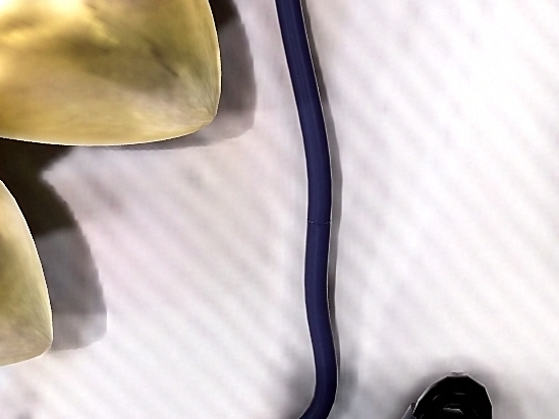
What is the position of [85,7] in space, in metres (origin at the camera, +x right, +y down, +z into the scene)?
(-0.037, -0.038, 0.227)

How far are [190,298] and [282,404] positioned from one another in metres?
0.038

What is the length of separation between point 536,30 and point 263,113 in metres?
0.065

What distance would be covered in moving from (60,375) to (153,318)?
1.13 inches

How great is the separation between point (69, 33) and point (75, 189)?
6.4 cm

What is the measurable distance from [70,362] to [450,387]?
3.76 inches

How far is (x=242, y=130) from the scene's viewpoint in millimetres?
281

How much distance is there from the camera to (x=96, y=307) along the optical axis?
0.295 metres

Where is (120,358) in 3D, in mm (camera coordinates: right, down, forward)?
(-40, 38, 301)

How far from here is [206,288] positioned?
0.967 feet

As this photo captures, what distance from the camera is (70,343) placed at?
0.299 metres

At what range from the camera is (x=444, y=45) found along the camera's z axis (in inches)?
10.86

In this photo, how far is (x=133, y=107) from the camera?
0.242m

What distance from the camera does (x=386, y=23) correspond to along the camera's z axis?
27.4cm

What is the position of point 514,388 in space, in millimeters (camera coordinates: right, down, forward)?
(60, 46, 308)

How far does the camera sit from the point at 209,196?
28.6 cm

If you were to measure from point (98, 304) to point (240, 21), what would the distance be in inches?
3.10

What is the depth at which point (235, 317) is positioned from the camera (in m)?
0.298
